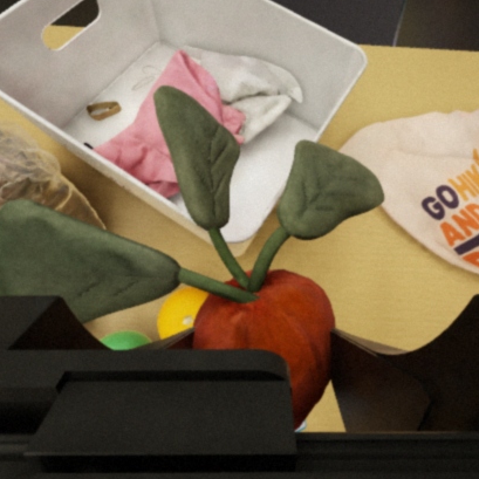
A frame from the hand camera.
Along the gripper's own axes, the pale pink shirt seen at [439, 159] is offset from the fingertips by 0.28 metres to the right, 0.00 metres up and 0.30 metres forward.
